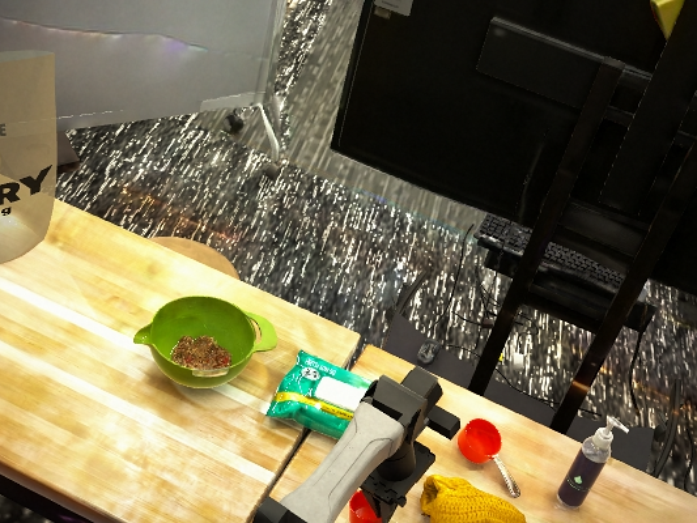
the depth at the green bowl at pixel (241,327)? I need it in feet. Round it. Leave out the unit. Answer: 6
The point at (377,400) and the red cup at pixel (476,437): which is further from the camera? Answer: red cup at pixel (476,437)
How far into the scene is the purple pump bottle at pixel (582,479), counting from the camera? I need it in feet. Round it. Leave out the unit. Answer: 5
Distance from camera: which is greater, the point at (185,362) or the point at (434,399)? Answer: point at (185,362)
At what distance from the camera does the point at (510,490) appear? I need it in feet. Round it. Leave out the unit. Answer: 5
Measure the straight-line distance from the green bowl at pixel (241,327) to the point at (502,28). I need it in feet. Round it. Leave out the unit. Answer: 3
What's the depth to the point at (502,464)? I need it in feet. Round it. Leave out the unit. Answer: 6
